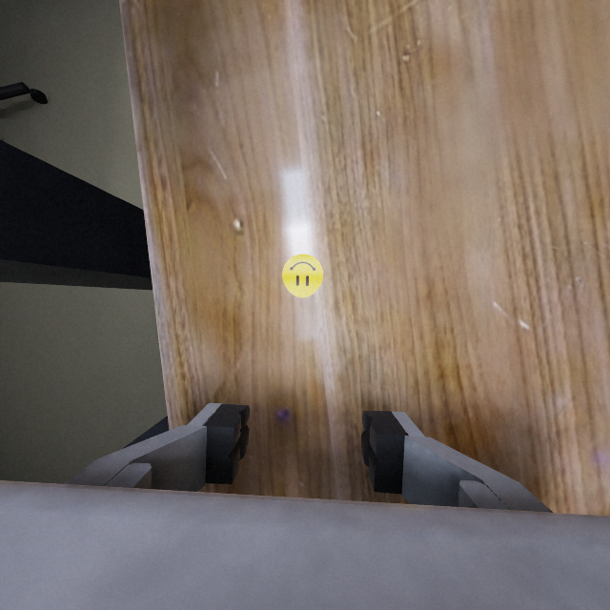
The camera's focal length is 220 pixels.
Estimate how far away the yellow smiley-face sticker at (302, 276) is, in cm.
13.3
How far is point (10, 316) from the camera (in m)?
1.18
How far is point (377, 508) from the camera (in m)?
0.03
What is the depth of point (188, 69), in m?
0.14
